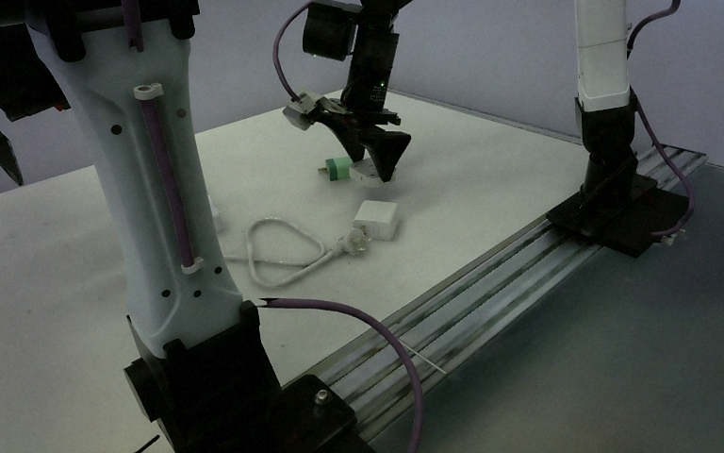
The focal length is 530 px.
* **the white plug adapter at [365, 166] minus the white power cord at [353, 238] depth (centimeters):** 12.1
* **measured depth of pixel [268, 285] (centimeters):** 64.8
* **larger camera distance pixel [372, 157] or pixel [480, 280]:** pixel [372, 157]
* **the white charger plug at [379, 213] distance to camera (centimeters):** 73.4
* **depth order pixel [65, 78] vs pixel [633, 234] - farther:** pixel [633, 234]
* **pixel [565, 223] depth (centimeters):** 71.0
